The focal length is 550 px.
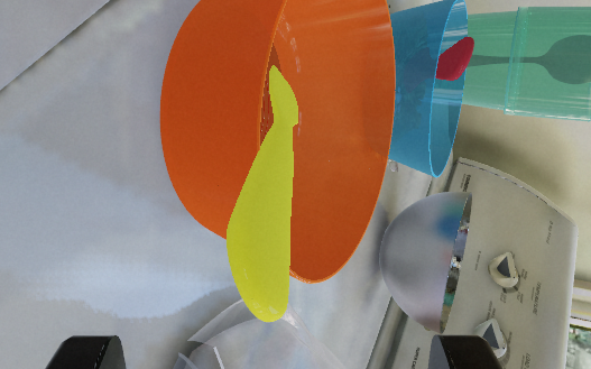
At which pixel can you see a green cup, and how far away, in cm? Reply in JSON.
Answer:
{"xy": [535, 73], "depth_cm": 39.6}

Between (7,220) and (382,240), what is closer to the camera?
(7,220)

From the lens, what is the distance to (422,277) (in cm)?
41.3

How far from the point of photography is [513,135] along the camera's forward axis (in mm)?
782

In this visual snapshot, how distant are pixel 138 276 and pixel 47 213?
4.6 cm

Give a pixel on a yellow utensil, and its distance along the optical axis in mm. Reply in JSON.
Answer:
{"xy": [260, 261], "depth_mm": 99}

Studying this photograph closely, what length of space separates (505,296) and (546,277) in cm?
8.3

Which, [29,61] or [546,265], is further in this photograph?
[546,265]

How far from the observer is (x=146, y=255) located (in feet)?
0.611

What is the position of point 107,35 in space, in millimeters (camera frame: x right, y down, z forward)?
(-55, -44, 159)

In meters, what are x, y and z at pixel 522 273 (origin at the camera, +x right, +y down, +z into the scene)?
(0.275, 0.107, 0.665)

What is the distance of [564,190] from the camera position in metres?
0.811

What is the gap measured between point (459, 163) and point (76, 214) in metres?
0.673

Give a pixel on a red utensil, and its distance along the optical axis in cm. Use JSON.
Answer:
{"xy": [450, 57], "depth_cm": 28.4}

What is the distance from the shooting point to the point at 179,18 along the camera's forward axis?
0.186m

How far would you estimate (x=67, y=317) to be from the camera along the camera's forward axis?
160 millimetres

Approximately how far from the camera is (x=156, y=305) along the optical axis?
0.195 metres

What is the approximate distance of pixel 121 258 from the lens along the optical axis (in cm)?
17.6

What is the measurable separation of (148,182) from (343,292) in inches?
9.12

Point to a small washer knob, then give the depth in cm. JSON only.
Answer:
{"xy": [505, 261], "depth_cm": 64.7}

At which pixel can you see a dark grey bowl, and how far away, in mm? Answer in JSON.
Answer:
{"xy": [432, 238], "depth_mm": 413}

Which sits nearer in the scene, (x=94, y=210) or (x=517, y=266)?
(x=94, y=210)
